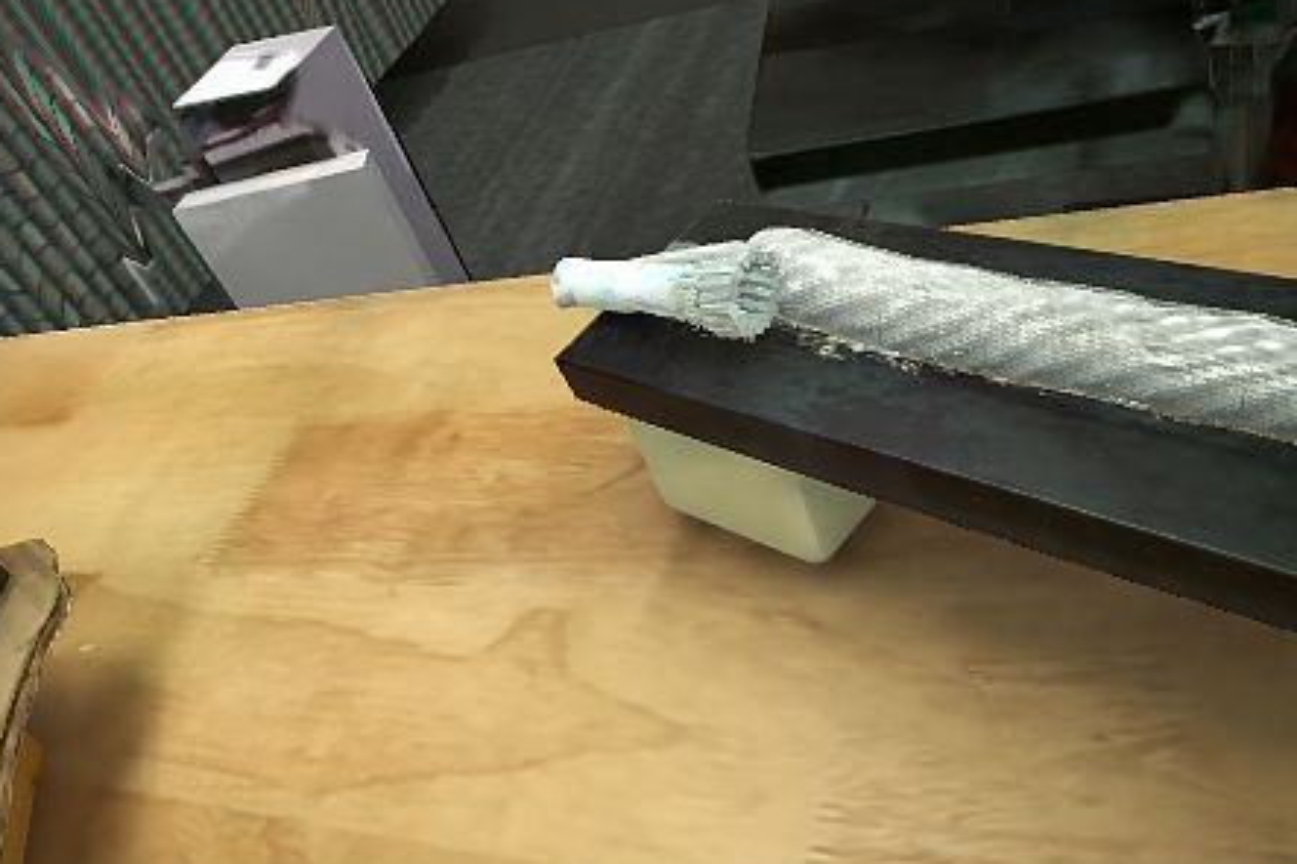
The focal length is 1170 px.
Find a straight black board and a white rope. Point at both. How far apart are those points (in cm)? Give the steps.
Straight black board: at (821, 408), depth ≈ 23.5 cm
White rope: at (1087, 355), depth ≈ 20.4 cm
Offset across the image ≈ 4.0 cm
Depth offset = 23.5 - 20.4 = 3.1 cm
Distance = sqrt(offset across the image^2 + depth offset^2) = sqrt(4.0^2 + 3.1^2) = 5.1 cm
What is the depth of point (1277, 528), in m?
0.179
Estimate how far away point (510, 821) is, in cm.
27.0
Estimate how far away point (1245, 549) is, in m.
0.179
